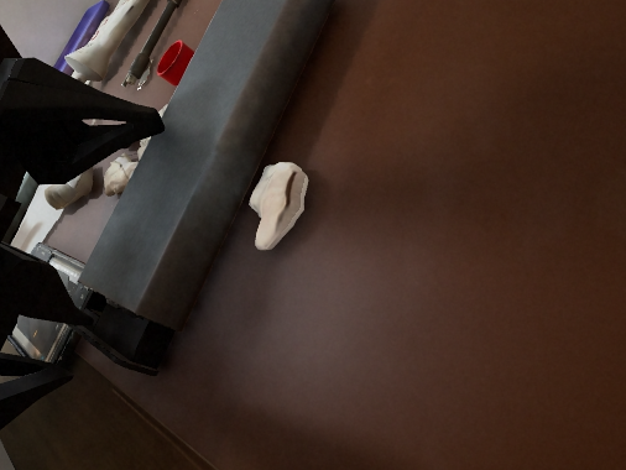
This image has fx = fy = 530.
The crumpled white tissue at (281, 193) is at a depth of 23.3 cm.
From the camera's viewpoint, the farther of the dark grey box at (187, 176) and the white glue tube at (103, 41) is the white glue tube.
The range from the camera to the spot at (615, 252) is 13.7 cm.
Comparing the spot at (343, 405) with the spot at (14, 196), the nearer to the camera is the spot at (343, 405).
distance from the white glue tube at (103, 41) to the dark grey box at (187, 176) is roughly 35.7 cm
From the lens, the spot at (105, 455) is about 25.9 cm away.
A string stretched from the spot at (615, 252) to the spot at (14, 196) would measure 32.0 cm.
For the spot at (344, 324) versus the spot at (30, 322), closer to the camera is the spot at (344, 324).
